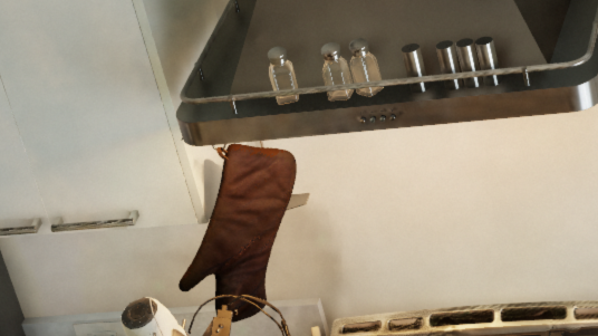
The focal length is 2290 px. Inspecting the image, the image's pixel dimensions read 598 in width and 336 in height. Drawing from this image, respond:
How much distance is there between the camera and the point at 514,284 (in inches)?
183.01

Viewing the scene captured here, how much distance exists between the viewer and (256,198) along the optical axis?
4.285 m

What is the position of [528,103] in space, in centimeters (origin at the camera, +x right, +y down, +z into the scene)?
(38.6, -10.9, 386.0)

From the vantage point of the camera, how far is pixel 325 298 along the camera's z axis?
188.14 inches

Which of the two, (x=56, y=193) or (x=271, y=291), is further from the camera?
(x=271, y=291)

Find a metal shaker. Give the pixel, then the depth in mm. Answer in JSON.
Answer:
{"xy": [486, 59], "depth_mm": 3863}

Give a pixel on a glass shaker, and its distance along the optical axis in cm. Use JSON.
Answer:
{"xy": [278, 60], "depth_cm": 397.1}

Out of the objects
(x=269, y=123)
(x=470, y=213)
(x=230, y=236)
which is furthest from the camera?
(x=470, y=213)

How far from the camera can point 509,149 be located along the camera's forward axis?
4480 mm

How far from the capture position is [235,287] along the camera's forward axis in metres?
4.352

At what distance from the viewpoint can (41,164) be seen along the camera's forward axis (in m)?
4.357

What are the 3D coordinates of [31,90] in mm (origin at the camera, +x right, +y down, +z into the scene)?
(-496, -143, 4271)

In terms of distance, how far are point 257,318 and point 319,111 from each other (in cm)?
95.9

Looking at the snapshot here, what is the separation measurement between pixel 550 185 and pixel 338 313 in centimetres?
56.9

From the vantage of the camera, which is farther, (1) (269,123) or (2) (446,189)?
(2) (446,189)

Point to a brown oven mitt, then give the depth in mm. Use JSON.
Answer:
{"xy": [260, 208], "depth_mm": 4300}

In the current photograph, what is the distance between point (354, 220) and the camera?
465.6cm

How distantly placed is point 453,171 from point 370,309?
400mm

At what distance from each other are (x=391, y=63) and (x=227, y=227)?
515mm

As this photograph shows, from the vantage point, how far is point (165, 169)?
4297mm
